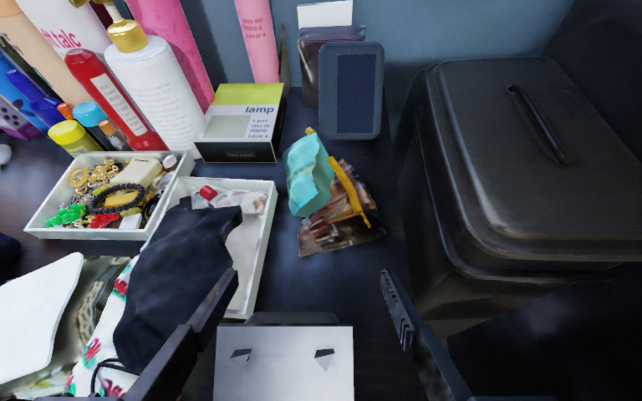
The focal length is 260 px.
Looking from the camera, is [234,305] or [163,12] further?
[163,12]

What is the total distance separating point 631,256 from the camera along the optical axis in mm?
260

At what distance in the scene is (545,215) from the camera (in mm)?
272

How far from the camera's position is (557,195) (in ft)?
0.937

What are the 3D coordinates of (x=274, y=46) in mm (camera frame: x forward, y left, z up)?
(443, 78, 260)

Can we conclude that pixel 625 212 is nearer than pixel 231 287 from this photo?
No

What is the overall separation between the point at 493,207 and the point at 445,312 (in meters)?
0.352

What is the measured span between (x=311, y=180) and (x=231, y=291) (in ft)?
0.579

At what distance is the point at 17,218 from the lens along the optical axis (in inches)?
14.44

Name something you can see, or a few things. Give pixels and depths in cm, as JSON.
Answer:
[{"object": "lamp box", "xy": [256, 135], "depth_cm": 38.2}, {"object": "white pump bottle", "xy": [155, 90], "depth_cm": 31.9}]

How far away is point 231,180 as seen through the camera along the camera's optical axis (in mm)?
351

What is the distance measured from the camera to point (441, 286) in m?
0.420

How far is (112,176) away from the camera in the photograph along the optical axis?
0.385m

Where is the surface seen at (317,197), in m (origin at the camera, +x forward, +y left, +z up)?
(0.311, 0.004, 0.003)

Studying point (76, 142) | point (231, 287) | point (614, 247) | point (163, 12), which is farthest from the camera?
point (76, 142)

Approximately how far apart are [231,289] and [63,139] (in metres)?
0.410

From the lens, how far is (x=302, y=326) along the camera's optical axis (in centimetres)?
5.3

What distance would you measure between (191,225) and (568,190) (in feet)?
1.366
